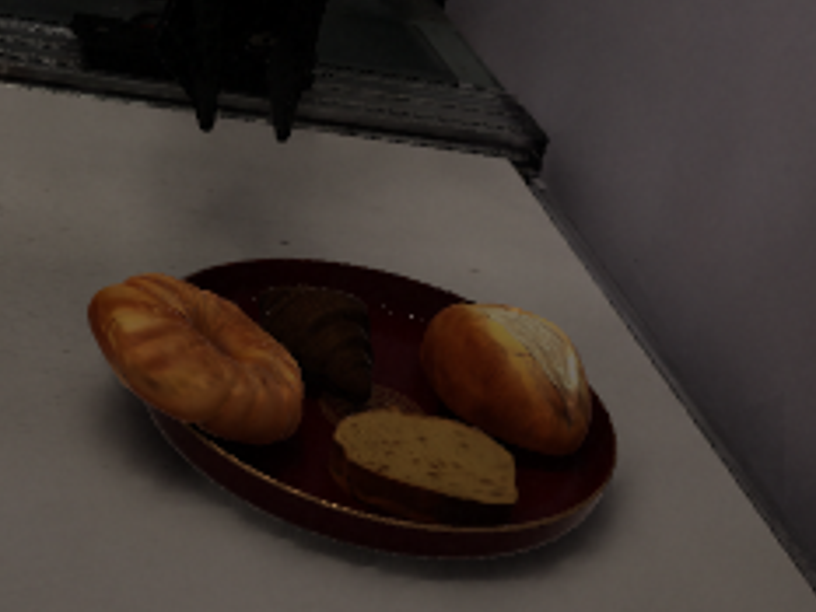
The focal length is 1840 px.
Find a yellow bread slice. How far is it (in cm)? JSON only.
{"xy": [481, 491], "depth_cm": 105.5}
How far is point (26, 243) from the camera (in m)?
1.210
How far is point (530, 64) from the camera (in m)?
1.711
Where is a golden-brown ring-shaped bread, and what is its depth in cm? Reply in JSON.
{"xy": [169, 323], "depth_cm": 101.9}
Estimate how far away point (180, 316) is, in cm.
103.5
